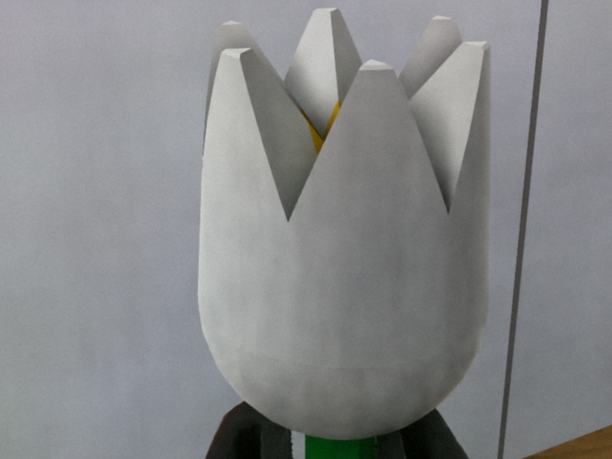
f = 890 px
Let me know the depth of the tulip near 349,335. Its depth is about 7.5 centimeters.
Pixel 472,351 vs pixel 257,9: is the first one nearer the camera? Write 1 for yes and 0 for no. 1
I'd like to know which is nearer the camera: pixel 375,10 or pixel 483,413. Pixel 375,10 is closest.
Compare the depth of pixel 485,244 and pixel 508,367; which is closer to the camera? Pixel 485,244.
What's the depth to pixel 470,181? Roughly 7.5 centimeters from the viewpoint.
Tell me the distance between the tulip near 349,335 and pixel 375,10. Roughly 29.3 centimeters in a straight line.
